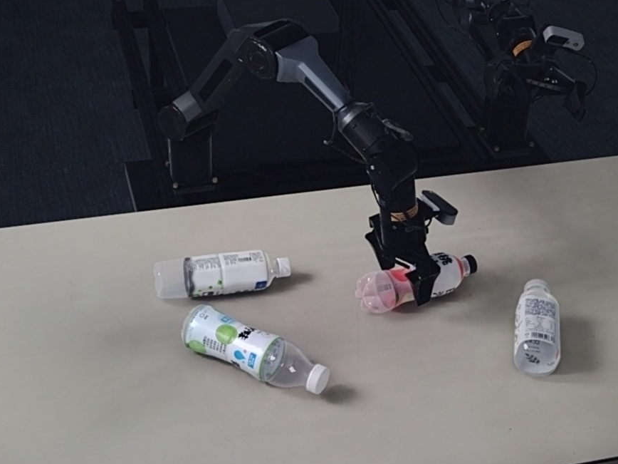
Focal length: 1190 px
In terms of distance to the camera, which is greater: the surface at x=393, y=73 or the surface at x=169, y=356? the surface at x=393, y=73
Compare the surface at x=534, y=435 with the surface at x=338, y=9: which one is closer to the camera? the surface at x=534, y=435
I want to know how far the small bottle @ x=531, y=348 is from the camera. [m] about 1.74 m
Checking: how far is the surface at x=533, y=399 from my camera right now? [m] about 1.74 m
